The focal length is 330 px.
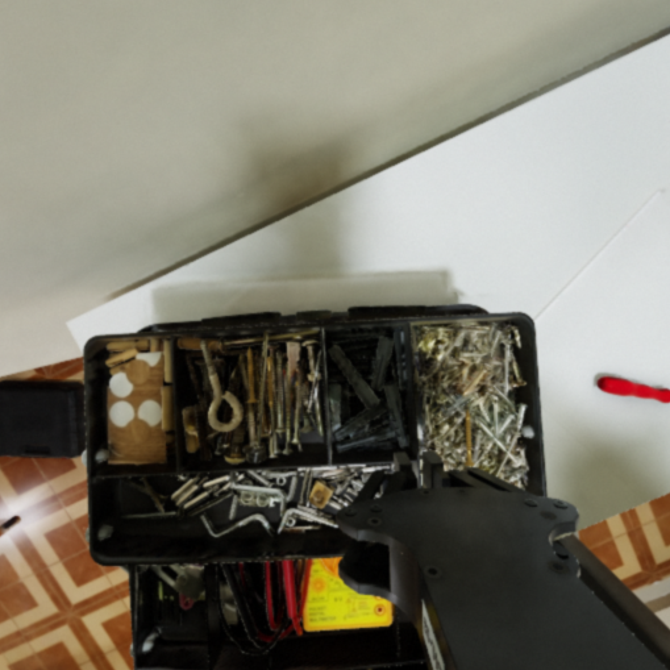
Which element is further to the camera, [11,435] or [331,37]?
[11,435]

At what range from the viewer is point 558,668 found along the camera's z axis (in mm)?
67

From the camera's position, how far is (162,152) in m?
0.212

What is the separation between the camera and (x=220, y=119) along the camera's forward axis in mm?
206

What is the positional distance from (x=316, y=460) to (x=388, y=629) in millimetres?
176

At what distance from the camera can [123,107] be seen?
6.51 inches

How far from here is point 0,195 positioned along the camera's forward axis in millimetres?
186

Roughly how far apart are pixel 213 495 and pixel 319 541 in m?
0.080

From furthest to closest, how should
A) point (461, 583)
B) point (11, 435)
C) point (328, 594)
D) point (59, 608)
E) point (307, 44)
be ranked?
point (59, 608) → point (11, 435) → point (328, 594) → point (307, 44) → point (461, 583)

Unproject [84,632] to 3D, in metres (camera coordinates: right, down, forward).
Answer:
(-0.954, 1.138, 1.267)

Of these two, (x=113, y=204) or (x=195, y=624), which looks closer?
(x=113, y=204)

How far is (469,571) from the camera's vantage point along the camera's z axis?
9.4cm

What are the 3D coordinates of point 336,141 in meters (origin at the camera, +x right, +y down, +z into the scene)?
(0.001, -0.180, 0.309)

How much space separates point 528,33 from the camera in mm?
277

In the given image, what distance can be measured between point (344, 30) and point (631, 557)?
6.085ft

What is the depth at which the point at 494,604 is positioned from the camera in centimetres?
8.3

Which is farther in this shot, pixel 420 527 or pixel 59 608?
pixel 59 608

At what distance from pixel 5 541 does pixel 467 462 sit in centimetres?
176.7

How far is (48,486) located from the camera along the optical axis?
1.194 metres

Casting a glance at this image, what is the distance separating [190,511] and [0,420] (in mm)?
1318

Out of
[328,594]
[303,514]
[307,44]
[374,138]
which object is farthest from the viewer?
[374,138]

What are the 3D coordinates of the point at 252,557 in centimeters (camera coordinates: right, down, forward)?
(-5.3, 14.2, 21.1)

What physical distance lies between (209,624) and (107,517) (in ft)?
0.381
